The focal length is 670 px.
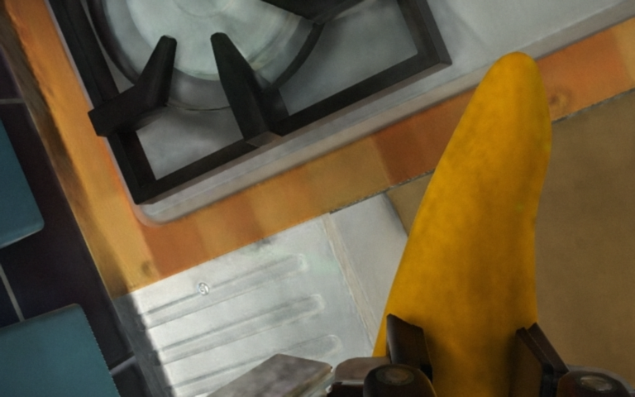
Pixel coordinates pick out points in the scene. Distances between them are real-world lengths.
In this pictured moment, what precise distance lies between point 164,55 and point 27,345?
0.11 metres

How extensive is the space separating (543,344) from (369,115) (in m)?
0.12

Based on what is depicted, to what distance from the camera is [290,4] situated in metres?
0.22

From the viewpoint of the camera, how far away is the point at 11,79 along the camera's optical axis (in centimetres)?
31.7

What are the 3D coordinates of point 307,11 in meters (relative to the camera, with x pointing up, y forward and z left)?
(0.062, 0.222, 0.003)

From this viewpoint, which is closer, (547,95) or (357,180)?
(547,95)

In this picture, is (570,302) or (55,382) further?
(570,302)

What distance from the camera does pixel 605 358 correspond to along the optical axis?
1.061 ft

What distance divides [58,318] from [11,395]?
3.6cm

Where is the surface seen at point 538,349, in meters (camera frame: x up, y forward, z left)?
(-0.030, 0.134, -0.044)

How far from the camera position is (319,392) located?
11.2 cm

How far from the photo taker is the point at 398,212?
0.36 meters

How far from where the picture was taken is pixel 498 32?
219 mm

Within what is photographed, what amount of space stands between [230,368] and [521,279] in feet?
0.62

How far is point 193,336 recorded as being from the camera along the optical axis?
1.005 feet

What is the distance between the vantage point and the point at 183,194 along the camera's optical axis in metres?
0.28

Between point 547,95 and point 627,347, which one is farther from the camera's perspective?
point 627,347
